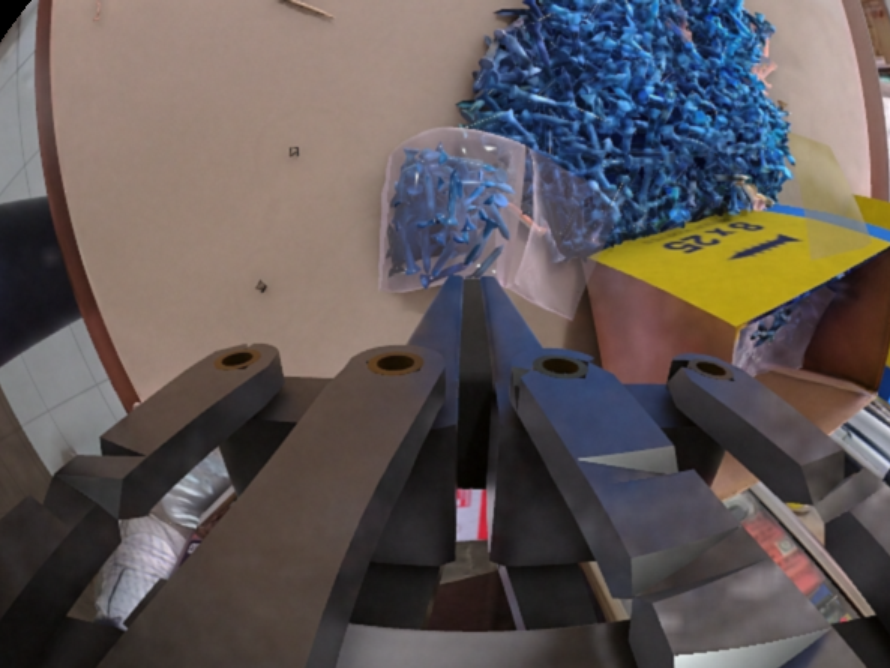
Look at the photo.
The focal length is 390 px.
Given the gripper's current pointing direction, how far ahead of the fingertips is the point at 835,373?
A: 0.21 meters
B: 0.45 meters
C: 0.05 meters
D: 0.10 meters
C: 0.05 meters
Relative to the gripper, is the point at 156,156 on the left?
A: No
B: Yes
B: Yes
Looking through the gripper camera, what's the vertical distance between the gripper's aim line and the point at 156,156?
A: down 0.07 meters
B: up 0.07 meters
B: up 0.07 meters
From the wrist cam's point of view, where is the point at 835,373 relative to the gripper's aim, horizontally and vertically?
A: right 0.23 meters and up 0.04 meters
B: left 0.23 meters and down 0.04 meters
C: left 0.23 meters and up 0.04 meters
D: right 0.23 meters and down 0.04 meters
D: right 0.23 meters and down 0.04 meters
